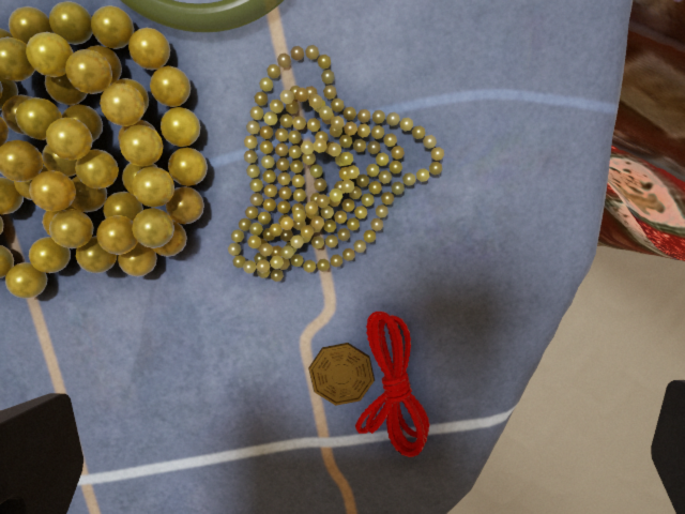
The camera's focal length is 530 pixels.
measured distance the gold bead necklace near <116, 235> to the small bead necklace near <316, 198> ... 0.058 m
the red cord bagua charm near <377, 321> → the spot at <325, 190> length ... 0.044 m
the small bead necklace near <316, 198> depth (from camera) ... 0.161 m
